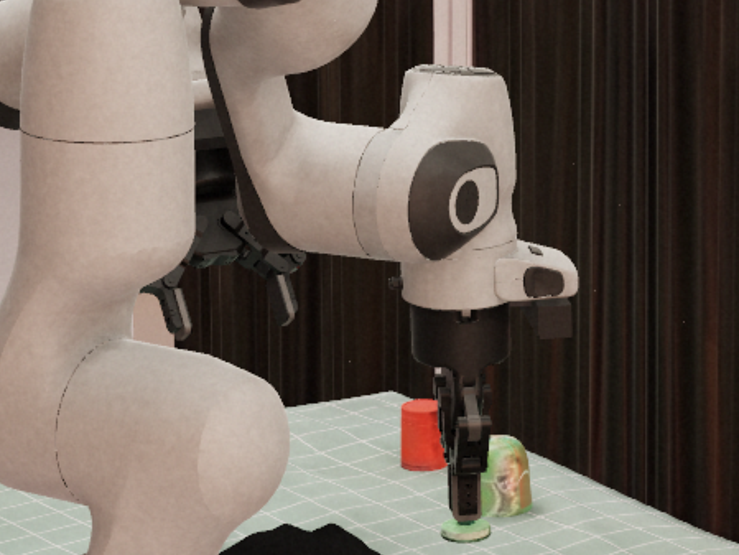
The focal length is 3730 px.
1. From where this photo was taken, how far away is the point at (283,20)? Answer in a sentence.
The picture puts the point at (283,20) at a depth of 2.50 m.
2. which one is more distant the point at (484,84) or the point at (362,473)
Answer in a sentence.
Of the pair the point at (484,84) and the point at (362,473), the one farther out is the point at (362,473).
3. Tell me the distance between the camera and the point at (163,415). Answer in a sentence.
Along the camera's viewing axis, the point at (163,415) is 2.32 m out.
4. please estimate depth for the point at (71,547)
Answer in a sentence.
As far as I can tell, the point at (71,547) is 3.17 m from the camera.
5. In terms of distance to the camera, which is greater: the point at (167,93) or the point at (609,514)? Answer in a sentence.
Ranking the point at (167,93) and the point at (609,514) by depth, the farther comes out as the point at (609,514).
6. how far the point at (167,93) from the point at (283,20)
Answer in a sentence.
As the crow flies, the point at (167,93) to the point at (283,20) is 0.21 m.
